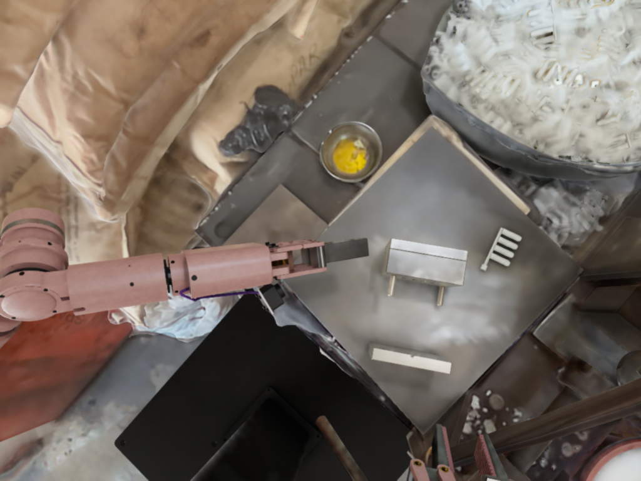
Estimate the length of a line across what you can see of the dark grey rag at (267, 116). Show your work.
True size ≈ 10.6 cm
Edge pixels: (250, 148), (281, 93)
Size in pixels = sqrt((281 - 250)^2 + (148 - 93)^2) = 63 px
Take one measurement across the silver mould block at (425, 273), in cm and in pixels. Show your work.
True size ≈ 10.2 cm
Edge pixels: (382, 266), (463, 280)
Size in pixels = sqrt((463 - 382)^2 + (280 - 266)^2) = 82 px
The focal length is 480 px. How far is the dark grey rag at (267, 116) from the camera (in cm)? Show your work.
Distance from the camera = focal length * true size / size in pixels = 480 * 10.6 / 63 = 80.8 cm
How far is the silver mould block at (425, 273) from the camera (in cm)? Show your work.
Distance from the camera = focal length * true size / size in pixels = 480 * 10.2 / 82 = 59.7 cm
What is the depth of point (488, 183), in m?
0.696
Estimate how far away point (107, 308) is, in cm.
45.2
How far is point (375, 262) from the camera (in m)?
0.692
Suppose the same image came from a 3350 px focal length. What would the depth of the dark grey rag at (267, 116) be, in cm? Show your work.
Distance from the camera = focal length * true size / size in pixels = 3350 * 10.6 / 63 = 563.7 cm
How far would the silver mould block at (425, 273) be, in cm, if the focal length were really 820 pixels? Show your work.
Distance from the camera = focal length * true size / size in pixels = 820 * 10.2 / 82 = 102.0 cm
